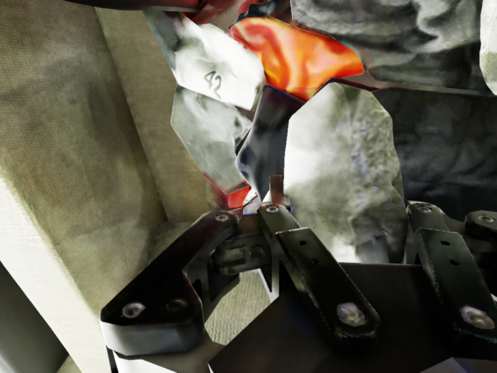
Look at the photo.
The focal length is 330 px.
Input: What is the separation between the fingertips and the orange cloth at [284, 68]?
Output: About 0.229m from the orange cloth at [284, 68].
